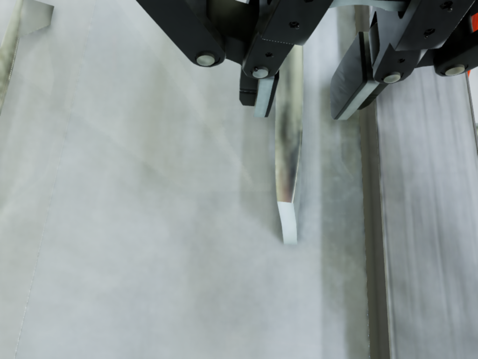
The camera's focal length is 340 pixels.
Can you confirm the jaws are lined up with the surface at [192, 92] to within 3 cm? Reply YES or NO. NO
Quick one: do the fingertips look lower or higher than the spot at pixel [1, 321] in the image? higher
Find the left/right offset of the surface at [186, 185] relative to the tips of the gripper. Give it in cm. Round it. left 6 cm
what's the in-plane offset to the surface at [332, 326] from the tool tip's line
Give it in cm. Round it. right 2 cm / down 11 cm
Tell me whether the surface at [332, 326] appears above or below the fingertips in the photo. below
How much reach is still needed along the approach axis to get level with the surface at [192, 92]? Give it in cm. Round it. about 5 cm
